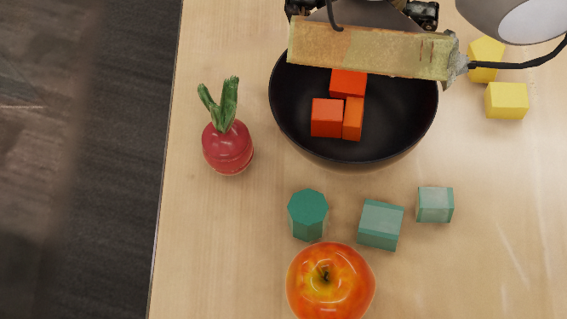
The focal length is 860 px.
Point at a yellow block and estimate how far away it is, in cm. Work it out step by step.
Location: (499, 101)
Edges: (484, 100), (528, 100)
Span in pixels = 528 - 484 = 44 px
Actual span ~ 4.8 cm
Distance from the camera = focal length * actual span / span in pixels = 860 * 4.8 / 44 = 93.8 cm
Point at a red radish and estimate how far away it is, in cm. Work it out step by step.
Location: (226, 146)
Edges: (202, 131), (243, 123)
Span in pixels = sqrt((243 - 202)**2 + (131 - 123)**2) = 42 px
Actual span ~ 4.1 cm
Distance from the camera = focal length * actual span / span in pixels = 860 * 4.1 / 42 = 84.0 cm
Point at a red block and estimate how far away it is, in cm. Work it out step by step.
Location: (324, 126)
Edges: (325, 137), (328, 99)
Span in pixels = sqrt((328 - 325)**2 + (137 - 99)**2) = 38 px
Actual span ~ 4.1 cm
Distance from the camera = focal length * actual span / span in pixels = 860 * 4.1 / 38 = 92.8 cm
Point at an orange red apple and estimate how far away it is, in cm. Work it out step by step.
Location: (328, 294)
Edges: (297, 254), (360, 318)
Span in pixels = sqrt((360 - 297)**2 + (318 - 254)**2) = 90 px
Actual span ~ 7.7 cm
Distance from the camera = focal length * actual span / span in pixels = 860 * 7.7 / 90 = 73.6 cm
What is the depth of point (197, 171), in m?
0.88
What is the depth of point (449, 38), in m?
0.68
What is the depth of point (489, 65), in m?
0.70
